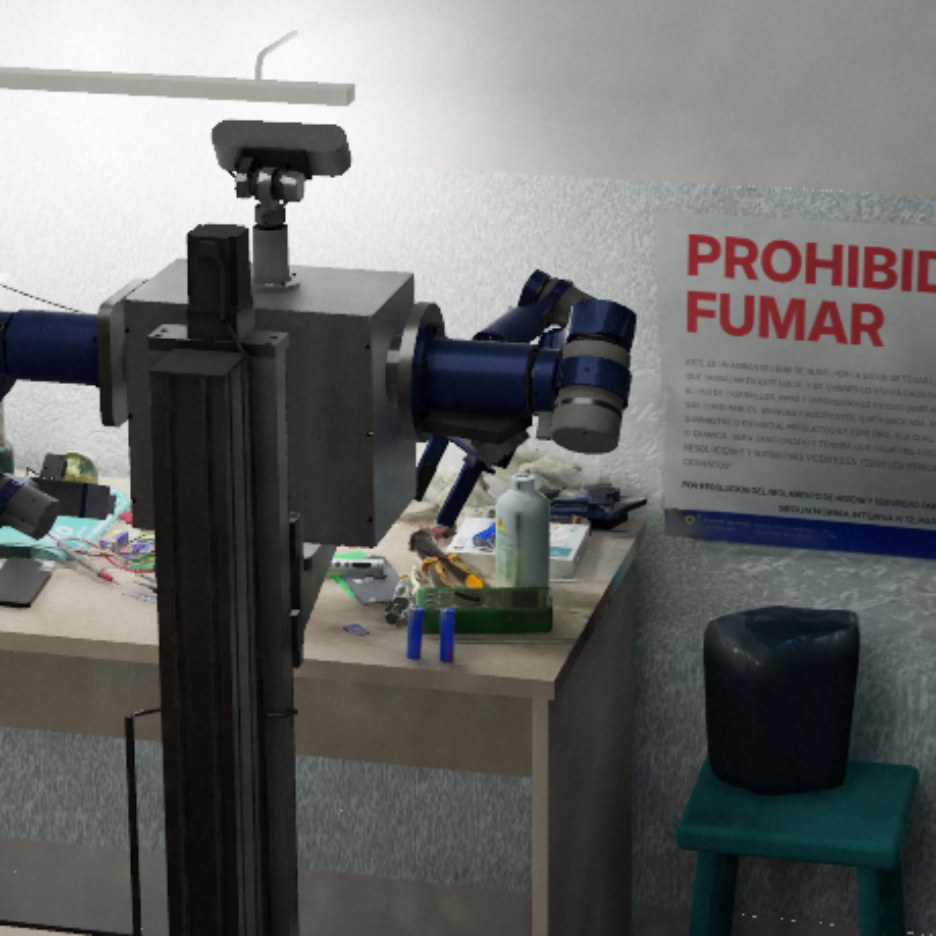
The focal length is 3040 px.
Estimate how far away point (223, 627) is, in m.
3.156
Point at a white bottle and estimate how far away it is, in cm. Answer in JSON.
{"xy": [527, 563], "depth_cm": 391.2}
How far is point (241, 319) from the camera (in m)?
3.163
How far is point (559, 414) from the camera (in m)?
3.260
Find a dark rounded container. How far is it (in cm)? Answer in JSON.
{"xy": [786, 673], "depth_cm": 405.5}
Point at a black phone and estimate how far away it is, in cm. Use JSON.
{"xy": [15, 584], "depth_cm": 395.3}
